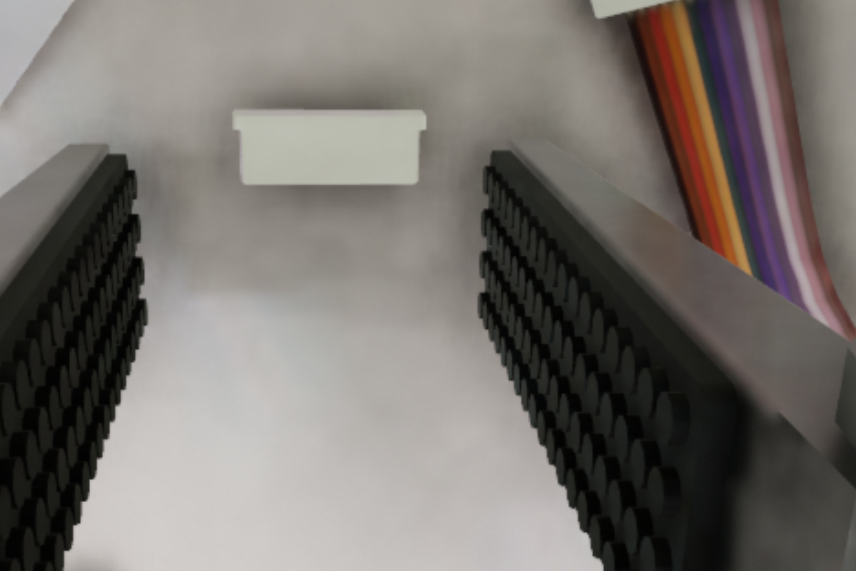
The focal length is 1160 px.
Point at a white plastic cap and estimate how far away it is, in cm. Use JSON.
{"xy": [331, 149], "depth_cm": 13.4}
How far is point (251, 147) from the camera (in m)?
0.133
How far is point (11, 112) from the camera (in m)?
0.134
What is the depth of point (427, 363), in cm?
15.1
